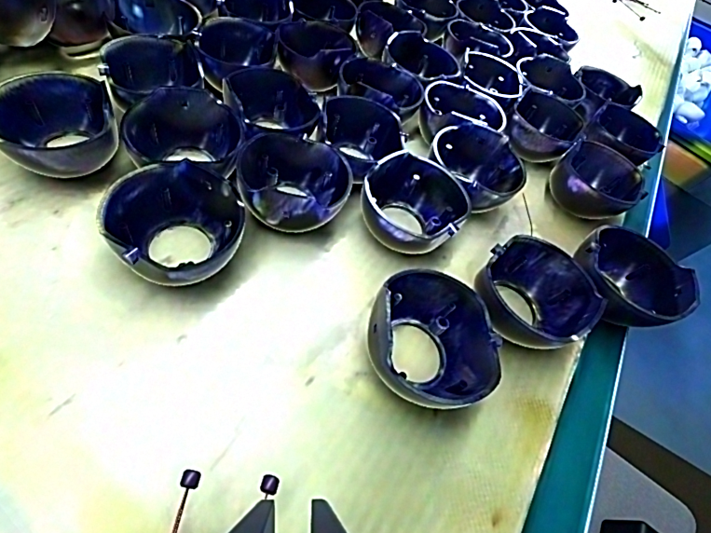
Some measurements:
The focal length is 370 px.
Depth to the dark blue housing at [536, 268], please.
24.6 centimetres
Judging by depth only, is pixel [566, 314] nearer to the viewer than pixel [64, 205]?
No
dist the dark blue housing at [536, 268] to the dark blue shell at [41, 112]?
31.5 centimetres
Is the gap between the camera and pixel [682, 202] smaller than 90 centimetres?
No
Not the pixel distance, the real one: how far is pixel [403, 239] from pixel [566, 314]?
10.7 centimetres
